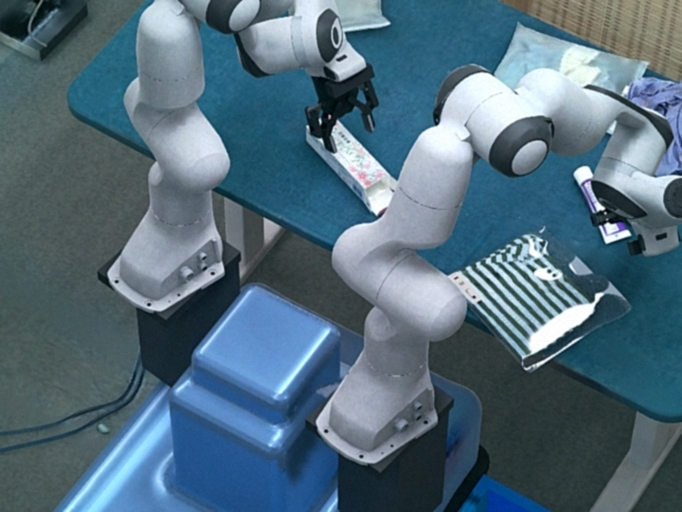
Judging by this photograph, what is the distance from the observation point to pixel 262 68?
4.372 metres

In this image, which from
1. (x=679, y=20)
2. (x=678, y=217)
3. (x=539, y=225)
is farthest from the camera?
(x=679, y=20)

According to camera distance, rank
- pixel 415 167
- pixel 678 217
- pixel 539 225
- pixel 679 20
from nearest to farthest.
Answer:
pixel 415 167 < pixel 678 217 < pixel 539 225 < pixel 679 20

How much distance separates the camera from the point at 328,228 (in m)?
4.568

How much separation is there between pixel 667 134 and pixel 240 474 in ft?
3.236

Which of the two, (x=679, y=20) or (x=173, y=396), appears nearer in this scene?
(x=173, y=396)

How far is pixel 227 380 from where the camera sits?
4.341 metres

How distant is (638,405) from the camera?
4338 mm

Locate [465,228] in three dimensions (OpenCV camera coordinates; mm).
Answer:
(232, -50, 4569)

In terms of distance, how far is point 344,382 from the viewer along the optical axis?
13.908ft

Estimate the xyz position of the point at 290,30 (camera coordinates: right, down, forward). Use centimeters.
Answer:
(-8.9, -39.8, 434.3)

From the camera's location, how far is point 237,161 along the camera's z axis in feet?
15.306

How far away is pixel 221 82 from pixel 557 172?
681mm

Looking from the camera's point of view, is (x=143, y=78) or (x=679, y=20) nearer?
(x=143, y=78)

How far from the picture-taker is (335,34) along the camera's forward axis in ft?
14.320

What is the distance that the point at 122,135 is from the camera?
15.439ft

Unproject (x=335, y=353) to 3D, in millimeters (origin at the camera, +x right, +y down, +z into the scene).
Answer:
(-10, 175, 4410)

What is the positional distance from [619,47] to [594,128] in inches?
53.98

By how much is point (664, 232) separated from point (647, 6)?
102.5cm

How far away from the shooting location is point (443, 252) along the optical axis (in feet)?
14.877

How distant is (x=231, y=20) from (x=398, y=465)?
2.855ft

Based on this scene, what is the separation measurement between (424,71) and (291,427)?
0.842 meters

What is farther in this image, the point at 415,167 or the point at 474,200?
the point at 474,200
